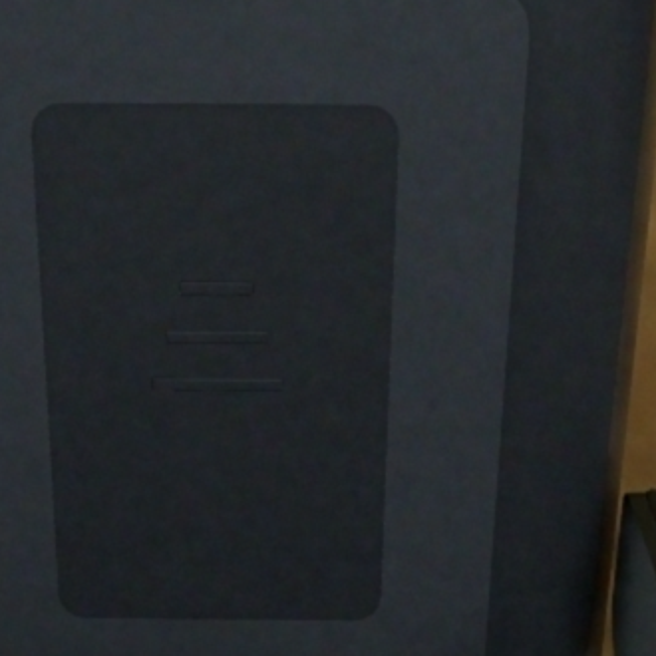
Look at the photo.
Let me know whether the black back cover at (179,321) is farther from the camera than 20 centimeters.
no

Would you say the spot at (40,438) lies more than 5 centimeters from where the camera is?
yes

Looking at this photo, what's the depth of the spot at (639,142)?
Somewhere near 10.4 centimeters.

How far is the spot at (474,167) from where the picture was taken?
The depth is 10.3 centimeters.

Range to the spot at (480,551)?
About 11.4 centimeters.

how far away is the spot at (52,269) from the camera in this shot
It's 10.5 centimeters away.

